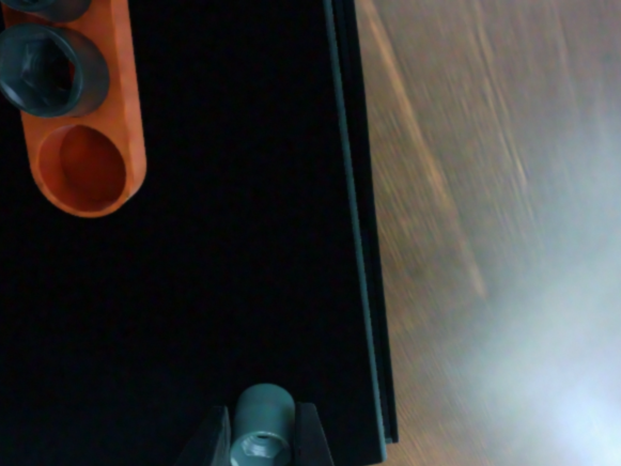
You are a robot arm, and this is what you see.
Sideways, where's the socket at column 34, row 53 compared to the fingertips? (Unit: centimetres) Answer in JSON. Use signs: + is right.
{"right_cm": -3.3}
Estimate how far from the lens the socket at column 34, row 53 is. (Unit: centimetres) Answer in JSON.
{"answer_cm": 7.2}
